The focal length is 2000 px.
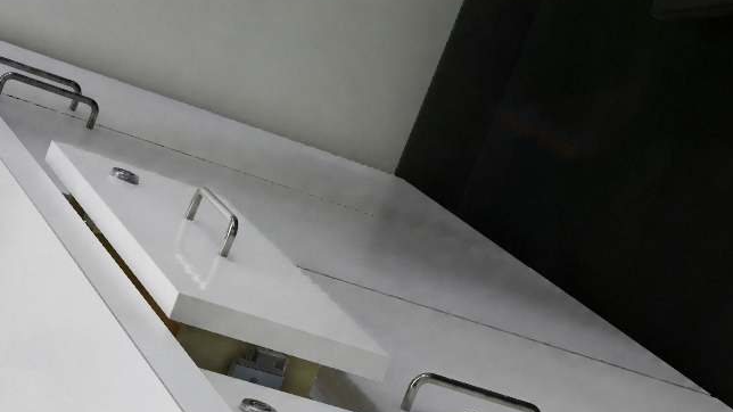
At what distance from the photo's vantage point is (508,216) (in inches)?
103.62

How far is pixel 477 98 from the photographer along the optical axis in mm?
2736

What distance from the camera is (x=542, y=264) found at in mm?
2516

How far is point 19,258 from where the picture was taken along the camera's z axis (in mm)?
1421

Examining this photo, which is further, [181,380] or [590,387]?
[590,387]

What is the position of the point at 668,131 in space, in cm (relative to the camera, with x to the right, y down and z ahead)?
(35.6, -8.8, 234.7)

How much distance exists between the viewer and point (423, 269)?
2.005 metres

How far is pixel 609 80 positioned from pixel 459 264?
0.482 m

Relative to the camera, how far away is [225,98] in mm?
2610

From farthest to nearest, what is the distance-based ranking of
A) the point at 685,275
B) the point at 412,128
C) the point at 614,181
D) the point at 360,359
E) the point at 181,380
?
the point at 412,128, the point at 614,181, the point at 685,275, the point at 360,359, the point at 181,380

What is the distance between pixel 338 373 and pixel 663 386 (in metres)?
0.563

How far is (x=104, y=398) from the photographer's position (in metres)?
1.172

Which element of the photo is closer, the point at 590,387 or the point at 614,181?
the point at 590,387

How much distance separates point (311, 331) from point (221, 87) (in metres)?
1.332

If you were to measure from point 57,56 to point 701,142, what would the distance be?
2.675ft

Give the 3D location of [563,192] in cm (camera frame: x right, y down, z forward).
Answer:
(25.0, -1.7, 252.1)

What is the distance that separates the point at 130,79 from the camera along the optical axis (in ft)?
8.385

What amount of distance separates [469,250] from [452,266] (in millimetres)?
169

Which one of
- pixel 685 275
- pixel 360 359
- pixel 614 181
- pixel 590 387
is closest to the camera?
pixel 360 359

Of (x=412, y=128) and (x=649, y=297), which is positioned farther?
(x=412, y=128)

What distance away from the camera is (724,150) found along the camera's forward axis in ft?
7.325

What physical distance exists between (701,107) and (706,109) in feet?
0.036

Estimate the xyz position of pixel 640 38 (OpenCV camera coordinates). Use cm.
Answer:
(33.9, -20.8, 246.8)
